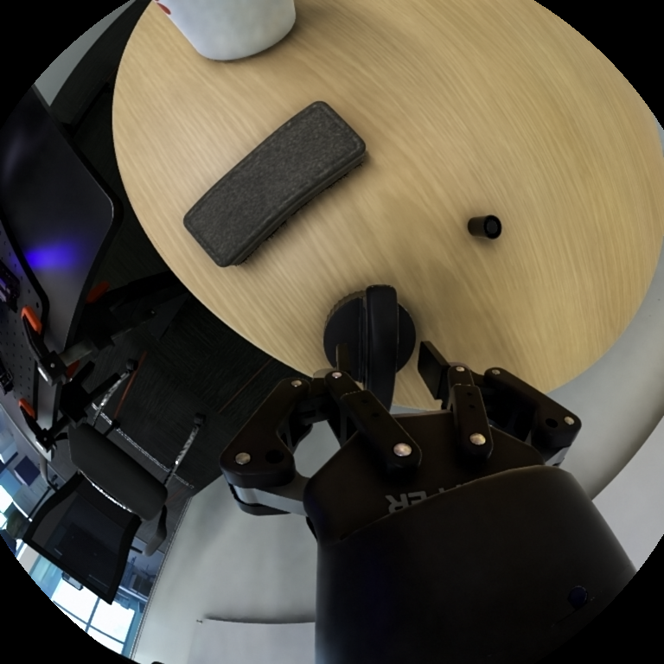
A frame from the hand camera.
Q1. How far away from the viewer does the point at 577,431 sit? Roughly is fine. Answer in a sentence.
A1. It's 7 centimeters away.

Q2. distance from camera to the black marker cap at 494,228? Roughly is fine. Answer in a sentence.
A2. Its depth is about 16 centimeters.

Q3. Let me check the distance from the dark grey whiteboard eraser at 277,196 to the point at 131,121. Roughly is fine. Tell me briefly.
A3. Best guess: 18 centimeters.

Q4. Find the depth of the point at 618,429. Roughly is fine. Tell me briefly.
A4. About 17 centimeters.

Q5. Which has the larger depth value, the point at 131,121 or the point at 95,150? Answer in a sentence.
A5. My answer is the point at 95,150.

